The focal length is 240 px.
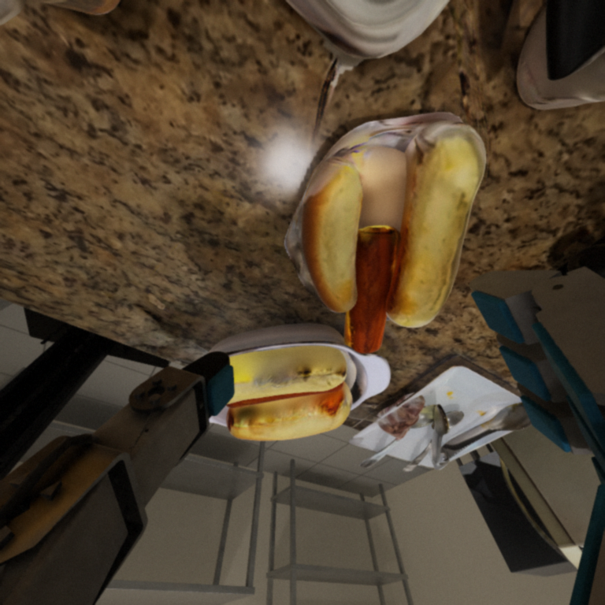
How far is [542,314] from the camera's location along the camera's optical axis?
3.09 inches

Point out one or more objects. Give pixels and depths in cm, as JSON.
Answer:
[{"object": "chopped meat", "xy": [409, 413], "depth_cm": 34.4}, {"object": "white oval serving dish", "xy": [375, 379], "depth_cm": 26.2}, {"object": "hot dog", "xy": [376, 185], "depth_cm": 16.3}]

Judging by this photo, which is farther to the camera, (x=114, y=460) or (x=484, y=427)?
(x=484, y=427)

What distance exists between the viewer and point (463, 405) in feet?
1.25

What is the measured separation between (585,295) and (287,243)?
15.8 cm

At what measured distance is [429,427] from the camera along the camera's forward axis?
0.41 m

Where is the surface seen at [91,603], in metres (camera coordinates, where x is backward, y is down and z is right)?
(-0.068, 0.084, -0.059)

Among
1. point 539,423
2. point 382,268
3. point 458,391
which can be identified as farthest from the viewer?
point 458,391

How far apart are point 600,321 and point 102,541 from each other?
0.15 m

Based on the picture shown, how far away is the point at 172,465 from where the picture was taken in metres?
0.10

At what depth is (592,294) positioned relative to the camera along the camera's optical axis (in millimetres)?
74

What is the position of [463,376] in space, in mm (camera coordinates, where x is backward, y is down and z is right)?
(-324, 99, 214)

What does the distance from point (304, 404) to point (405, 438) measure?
277mm

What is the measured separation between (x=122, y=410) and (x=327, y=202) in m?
0.15

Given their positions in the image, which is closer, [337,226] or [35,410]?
[337,226]

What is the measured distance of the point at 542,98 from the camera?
15.6 centimetres

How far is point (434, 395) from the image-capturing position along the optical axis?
1.190ft

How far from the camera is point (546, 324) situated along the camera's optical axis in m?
0.07
